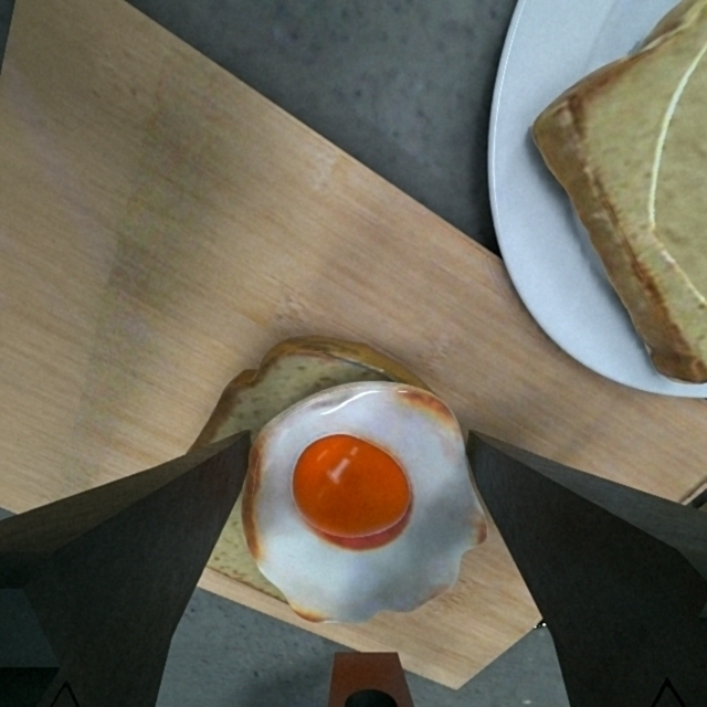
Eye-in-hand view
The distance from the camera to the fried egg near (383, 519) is 5 in.
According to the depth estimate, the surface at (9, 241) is 6 in from the camera.
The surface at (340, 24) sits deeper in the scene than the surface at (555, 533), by 2 in.
